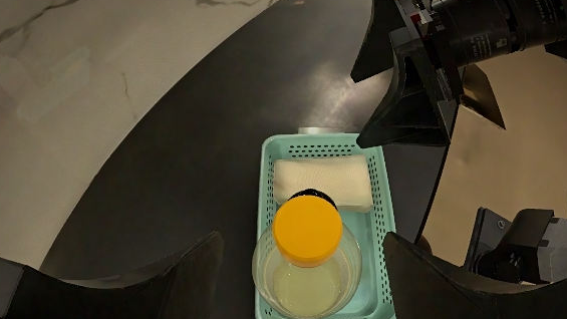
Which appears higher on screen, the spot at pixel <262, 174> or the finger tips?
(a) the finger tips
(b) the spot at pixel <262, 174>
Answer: b
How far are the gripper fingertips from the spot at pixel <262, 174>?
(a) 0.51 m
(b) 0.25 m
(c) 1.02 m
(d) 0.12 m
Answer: b
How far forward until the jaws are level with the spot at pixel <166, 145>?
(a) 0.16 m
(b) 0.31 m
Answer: b
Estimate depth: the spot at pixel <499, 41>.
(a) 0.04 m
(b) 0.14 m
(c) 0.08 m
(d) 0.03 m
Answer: b
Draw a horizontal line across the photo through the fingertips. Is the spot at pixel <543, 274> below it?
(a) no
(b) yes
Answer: b
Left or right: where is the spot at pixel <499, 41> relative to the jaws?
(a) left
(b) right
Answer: b
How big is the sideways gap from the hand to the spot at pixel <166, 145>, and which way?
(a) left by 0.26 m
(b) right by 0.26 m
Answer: a
